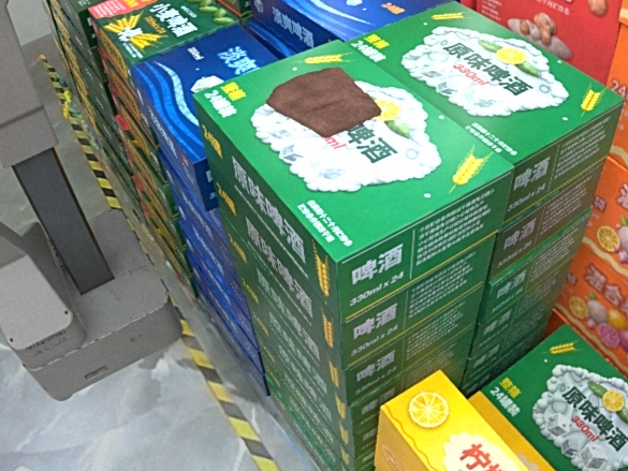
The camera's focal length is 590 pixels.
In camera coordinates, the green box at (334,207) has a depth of 26.9 inches.
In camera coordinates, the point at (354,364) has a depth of 32.3 inches.
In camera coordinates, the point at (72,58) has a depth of 83.5 inches.
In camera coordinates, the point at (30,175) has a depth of 54.3 inches.
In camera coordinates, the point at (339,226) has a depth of 26.1 inches.
